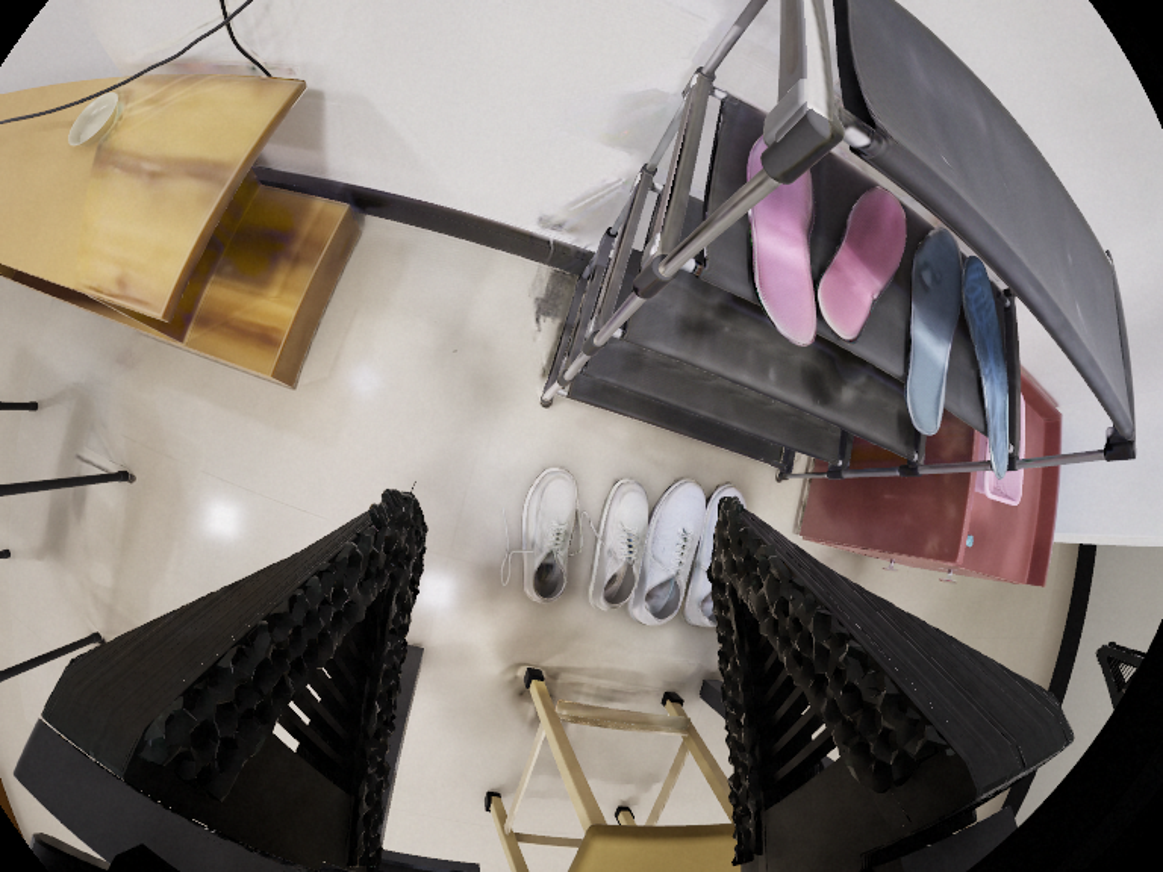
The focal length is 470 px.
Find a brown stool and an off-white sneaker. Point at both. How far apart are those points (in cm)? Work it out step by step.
Brown stool: pixel (606, 839), depth ≈ 39.9 cm
Off-white sneaker: pixel (617, 566), depth ≈ 78.3 cm
Difference across the image ≈ 23.5 cm
Depth difference = 78.3 - 39.9 = 38.4 cm
Distance = √(difference across the image² + depth difference²) = √(23.5² + 38.4²) = 45.0 cm
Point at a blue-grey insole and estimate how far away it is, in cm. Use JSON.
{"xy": [938, 312], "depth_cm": 41.3}
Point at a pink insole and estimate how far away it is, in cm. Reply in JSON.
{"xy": [776, 273], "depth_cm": 34.7}
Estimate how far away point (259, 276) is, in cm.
66.2
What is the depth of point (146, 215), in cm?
34.3
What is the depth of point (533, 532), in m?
0.782
